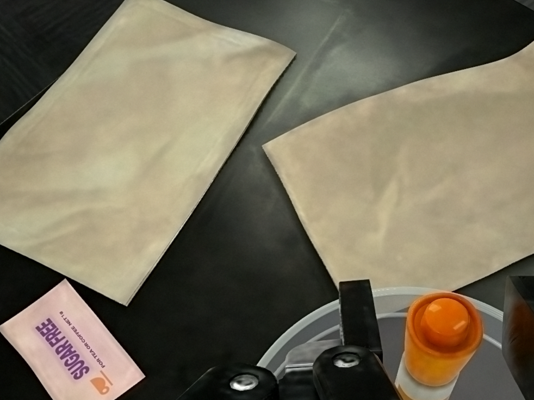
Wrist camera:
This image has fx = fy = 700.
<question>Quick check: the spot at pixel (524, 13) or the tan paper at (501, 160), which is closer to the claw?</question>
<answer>the tan paper at (501, 160)</answer>
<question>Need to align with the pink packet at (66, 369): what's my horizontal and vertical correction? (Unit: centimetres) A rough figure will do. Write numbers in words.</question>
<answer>thirteen centimetres left and eight centimetres down</answer>
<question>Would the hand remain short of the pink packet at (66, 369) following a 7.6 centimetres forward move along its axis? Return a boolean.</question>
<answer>true</answer>
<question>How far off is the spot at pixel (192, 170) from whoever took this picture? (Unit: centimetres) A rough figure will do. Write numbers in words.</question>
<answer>thirty-four centimetres</answer>
